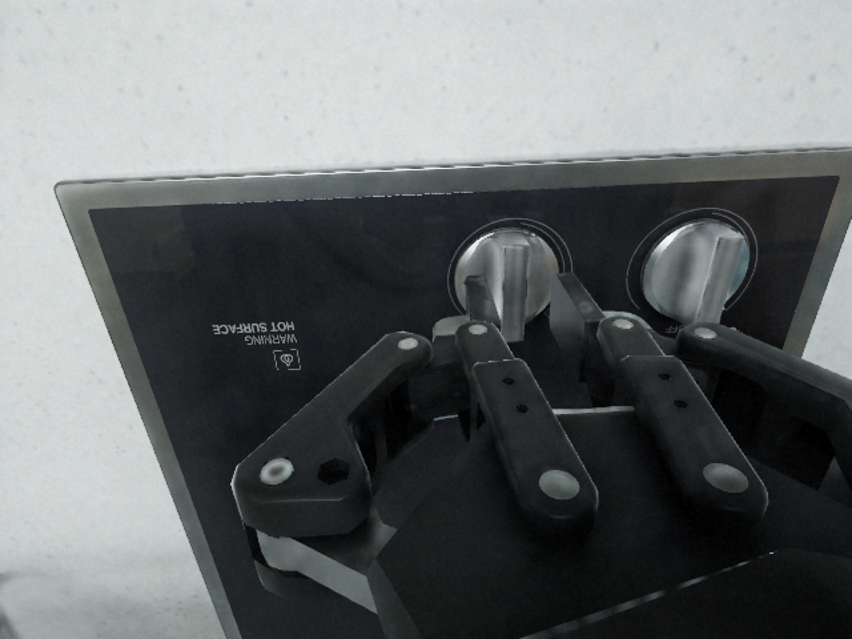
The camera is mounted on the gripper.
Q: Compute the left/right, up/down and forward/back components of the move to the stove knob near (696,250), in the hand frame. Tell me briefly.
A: Roughly 7.0 cm right, 1.1 cm up and 1.7 cm forward.
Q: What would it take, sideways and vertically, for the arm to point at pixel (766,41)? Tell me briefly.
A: About 8.4 cm right and 8.0 cm up.
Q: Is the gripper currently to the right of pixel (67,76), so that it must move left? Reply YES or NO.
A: YES
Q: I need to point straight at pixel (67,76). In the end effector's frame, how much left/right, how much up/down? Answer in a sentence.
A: The sideways and vertical offset from the gripper's axis to pixel (67,76) is 15.3 cm left and 7.0 cm up.
